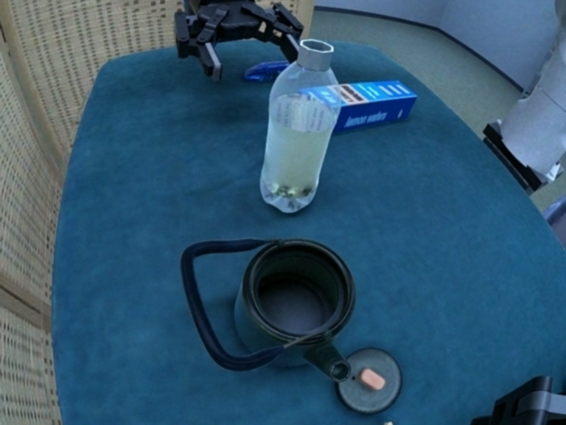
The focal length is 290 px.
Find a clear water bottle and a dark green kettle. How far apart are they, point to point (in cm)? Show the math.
Clear water bottle: pixel (289, 143), depth ≈ 22.6 cm
Dark green kettle: pixel (292, 299), depth ≈ 24.0 cm
Difference across the image ≈ 13.0 cm
Depth difference = 24.0 - 22.6 = 1.4 cm
Straight-line distance = √(difference across the image² + depth difference²) = √(13.0² + 1.4²) = 13.1 cm
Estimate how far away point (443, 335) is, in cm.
23.7
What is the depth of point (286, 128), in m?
0.215
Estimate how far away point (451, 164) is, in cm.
40.2
